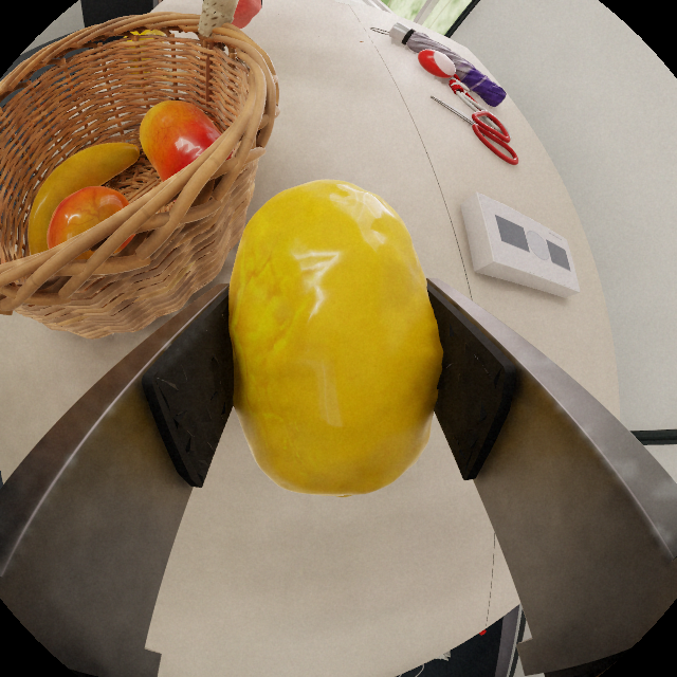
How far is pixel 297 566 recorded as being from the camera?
0.522ft

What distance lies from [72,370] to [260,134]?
17.9 cm

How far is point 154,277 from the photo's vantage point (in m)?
0.096

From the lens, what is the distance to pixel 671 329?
35.7 cm

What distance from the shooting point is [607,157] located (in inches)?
15.90

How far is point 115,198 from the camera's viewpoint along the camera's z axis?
107 mm

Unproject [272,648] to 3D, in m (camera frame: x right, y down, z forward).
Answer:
(-0.052, 0.246, 0.134)

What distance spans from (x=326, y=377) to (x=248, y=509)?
0.159 metres

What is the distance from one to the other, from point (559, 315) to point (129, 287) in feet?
1.377

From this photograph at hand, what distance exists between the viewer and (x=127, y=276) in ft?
0.272

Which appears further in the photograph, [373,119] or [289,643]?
[373,119]

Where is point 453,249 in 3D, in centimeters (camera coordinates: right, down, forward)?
(10.7, -8.3, 25.1)

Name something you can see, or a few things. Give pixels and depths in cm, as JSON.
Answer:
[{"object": "yellow fruit", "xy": [304, 307], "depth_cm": 5.0}, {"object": "white box", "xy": [508, 258], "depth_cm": 23.6}, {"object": "wicker basket", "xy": [168, 276], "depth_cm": 10.3}, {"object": "red scissors", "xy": [475, 122], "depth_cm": 32.0}]

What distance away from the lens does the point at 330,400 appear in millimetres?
48

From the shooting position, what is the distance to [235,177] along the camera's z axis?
3.17 inches

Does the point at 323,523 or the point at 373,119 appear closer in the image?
the point at 323,523

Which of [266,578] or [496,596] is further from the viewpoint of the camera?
[496,596]

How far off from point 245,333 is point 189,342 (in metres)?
0.013
